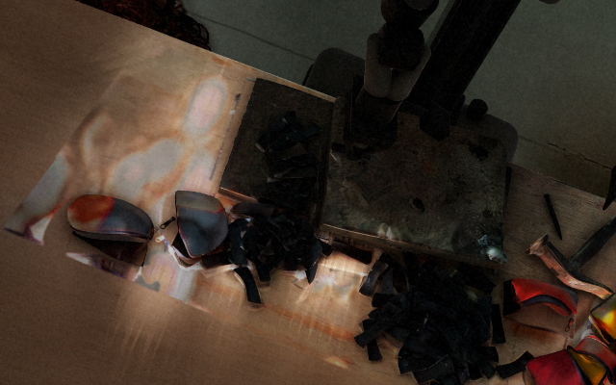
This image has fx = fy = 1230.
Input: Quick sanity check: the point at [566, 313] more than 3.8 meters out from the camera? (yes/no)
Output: No
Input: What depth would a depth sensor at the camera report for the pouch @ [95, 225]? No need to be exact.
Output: Close to 1.6 meters.
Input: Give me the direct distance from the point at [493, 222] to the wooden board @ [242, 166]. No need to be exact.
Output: That's roughly 0.4 meters.
